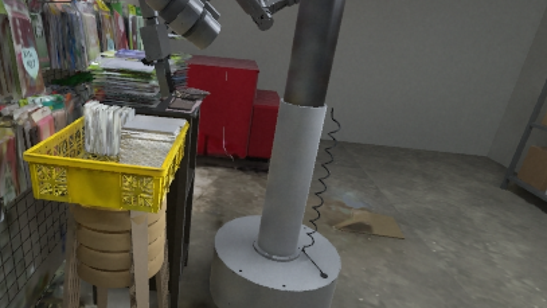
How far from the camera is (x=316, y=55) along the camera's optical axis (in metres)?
1.19

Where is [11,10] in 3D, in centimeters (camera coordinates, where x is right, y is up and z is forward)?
(-54.3, 29.8, 66.3)

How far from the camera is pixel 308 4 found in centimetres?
115.5

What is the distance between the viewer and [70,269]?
0.92m

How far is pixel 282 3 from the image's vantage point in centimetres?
151.6

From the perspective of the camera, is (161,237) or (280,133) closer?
(161,237)

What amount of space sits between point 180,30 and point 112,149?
0.50 metres

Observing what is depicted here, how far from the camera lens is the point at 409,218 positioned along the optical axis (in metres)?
2.61

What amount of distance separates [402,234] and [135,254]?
183.3cm

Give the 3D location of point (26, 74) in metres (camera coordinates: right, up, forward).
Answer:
(-0.539, 0.173, 0.700)

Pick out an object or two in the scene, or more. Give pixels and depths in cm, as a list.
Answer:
- yellow plastic crate [104, 180]: 74.9 cm
- hanging pack [27, 58]: 70.6 cm

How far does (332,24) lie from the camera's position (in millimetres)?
1171

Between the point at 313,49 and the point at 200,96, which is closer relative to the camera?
the point at 313,49

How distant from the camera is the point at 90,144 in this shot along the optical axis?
1014 mm

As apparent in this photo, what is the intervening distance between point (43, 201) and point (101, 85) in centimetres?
55.7

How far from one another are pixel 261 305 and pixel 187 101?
77.4 centimetres

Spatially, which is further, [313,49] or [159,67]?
[313,49]

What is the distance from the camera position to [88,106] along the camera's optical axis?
3.203 ft
